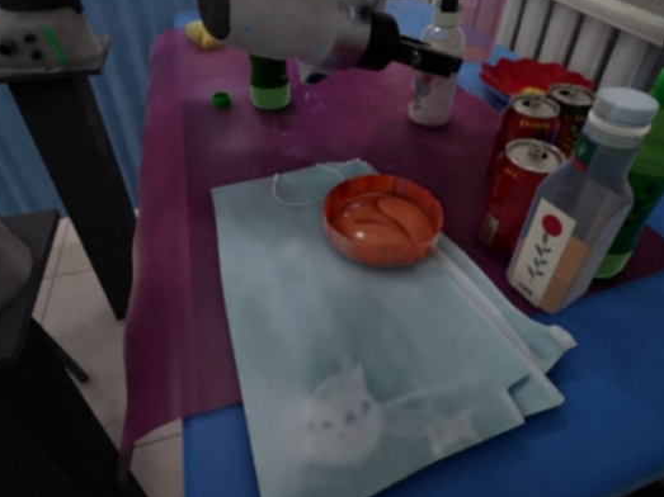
Query: Verify: width of the shallow round orange container > 200 millimeters? Answer yes or no.
Result: no
Query: What distance is the pale blue-grey bag from the camera at? Use millimetres.
Result: about 379 millimeters
Query: For a 60 millimeters opening, is the clear bottle at pixel 577,223 narrow enough? Answer yes or no.
Result: no
Query: Estimate depth: the clear bottle at pixel 577,223. Use millimetres.
Result: about 351 millimeters
Query: From this vantage point, how far off is the shallow round orange container? Use millimetres.
Result: about 455 millimeters
Query: Report the point-to-point distance between the pale blue-grey bag at pixel 330,320 and the clear bottle at pixel 577,223. Use millimetres.
Result: about 215 millimeters
